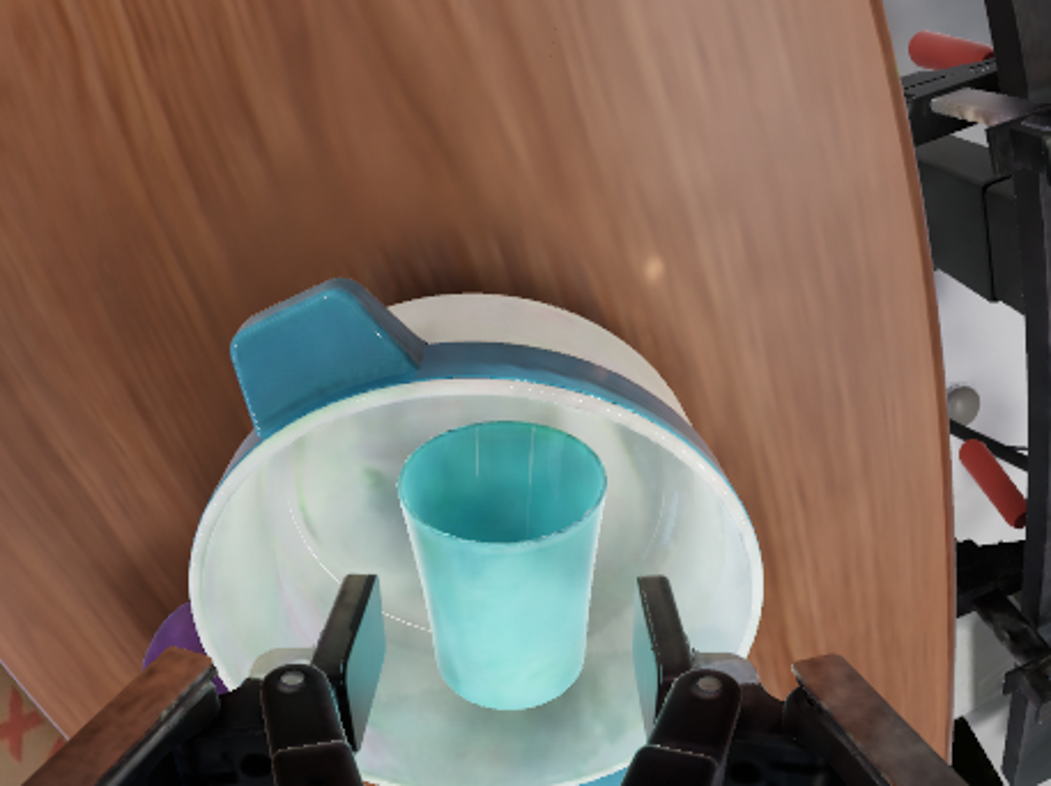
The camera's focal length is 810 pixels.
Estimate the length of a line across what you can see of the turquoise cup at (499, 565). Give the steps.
Real span ≈ 4.1 cm
Edge pixels: (416, 565), (593, 565)
Span in pixels = 593 − 416 = 177 px
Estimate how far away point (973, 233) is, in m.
0.46
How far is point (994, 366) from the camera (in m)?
1.11
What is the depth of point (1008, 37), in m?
0.24
